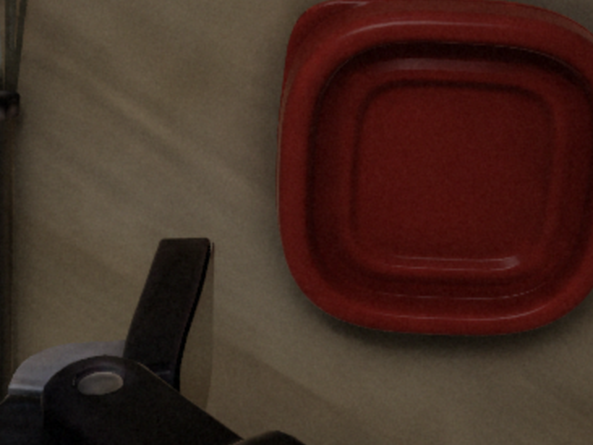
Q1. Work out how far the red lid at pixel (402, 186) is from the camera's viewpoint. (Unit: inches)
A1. 8.6

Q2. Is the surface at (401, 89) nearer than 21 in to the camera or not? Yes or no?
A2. yes

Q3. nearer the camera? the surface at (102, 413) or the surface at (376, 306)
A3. surface at (102, 413)

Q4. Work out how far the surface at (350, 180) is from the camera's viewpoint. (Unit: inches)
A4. 8.6

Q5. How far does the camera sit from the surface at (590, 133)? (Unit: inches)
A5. 8.4

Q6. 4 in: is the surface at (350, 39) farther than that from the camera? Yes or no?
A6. yes

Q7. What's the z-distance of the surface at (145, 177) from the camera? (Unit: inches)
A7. 8.9

